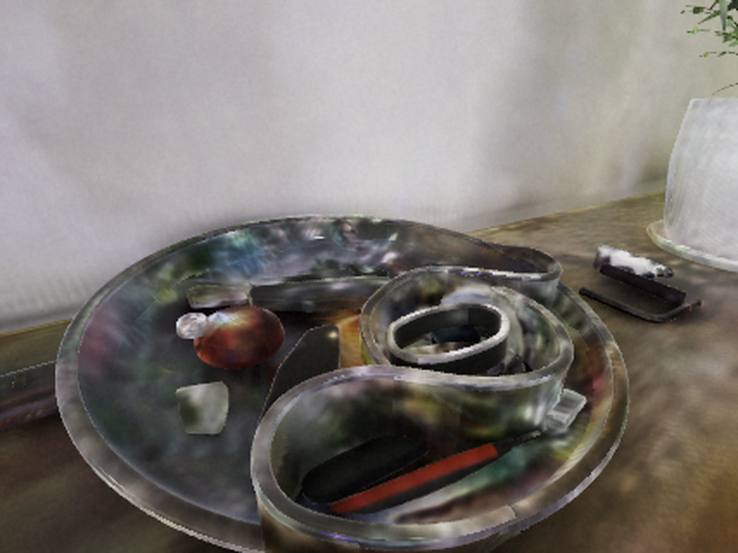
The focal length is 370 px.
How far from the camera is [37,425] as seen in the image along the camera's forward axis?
0.610 ft

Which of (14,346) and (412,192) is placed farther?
(412,192)

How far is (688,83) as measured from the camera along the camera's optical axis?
644 millimetres

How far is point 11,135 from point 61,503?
0.204 meters

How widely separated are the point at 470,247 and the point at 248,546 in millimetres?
258

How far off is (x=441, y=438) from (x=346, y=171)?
26.0 cm

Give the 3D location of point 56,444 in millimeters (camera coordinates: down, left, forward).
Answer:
(76, 141, 176)

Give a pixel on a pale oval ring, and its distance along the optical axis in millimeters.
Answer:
[477,363], 177 millimeters

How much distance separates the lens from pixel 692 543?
0.131m

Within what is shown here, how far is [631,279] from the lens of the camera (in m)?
0.322

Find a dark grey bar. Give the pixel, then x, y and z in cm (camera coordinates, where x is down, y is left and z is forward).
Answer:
[325, 481], at (7.1, 1.5, 13.0)

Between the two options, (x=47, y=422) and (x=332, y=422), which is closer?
(x=332, y=422)

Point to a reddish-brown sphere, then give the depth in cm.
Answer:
(239, 325), 19.6 cm

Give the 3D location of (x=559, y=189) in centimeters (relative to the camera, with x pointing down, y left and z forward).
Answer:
(-13.2, -28.9, 54.3)

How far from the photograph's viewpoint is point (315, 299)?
257mm

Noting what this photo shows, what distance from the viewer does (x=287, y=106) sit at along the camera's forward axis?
0.297 meters

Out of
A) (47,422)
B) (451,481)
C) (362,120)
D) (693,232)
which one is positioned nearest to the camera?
(451,481)

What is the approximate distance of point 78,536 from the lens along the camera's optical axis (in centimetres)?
13.9

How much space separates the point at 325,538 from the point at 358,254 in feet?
0.831

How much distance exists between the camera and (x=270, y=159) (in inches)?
12.01
